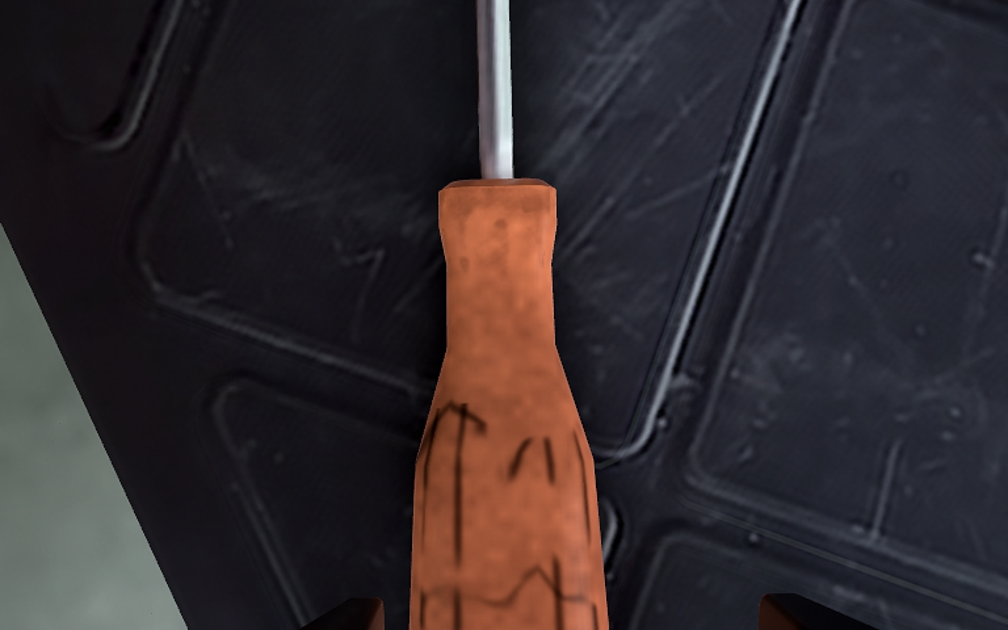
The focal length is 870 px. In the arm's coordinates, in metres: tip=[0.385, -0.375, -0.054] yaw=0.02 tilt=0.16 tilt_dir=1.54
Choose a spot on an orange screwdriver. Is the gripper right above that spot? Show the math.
Orange screwdriver: pixel (509, 482)
Going straight down, the gripper lands at: (557, 588)
Error right in the image ~ -0.007 m
Error up in the image ~ 0.015 m
Image right, in the arm's axes = (cos(yaw), sin(yaw)) = (cos(0.02), sin(0.02)) = (1.000, 0.020)
Image up, in the arm's axes = (-sin(yaw), cos(yaw)) = (-0.020, 1.000)
Move = error right * image right + error up * image up = -0.007 * (1.000, 0.020) + 0.015 * (-0.020, 1.000) = (-0.007, 0.015) m
Goal = tip + move = (0.385, -0.375) + (-0.007, 0.015) = (0.378, -0.360) m
Length of the move = sqrt((-0.007)**2 + 0.015**2) = 0.017 m
Lined up (within 0.02 m)? 0.017 < 0.02, so yes
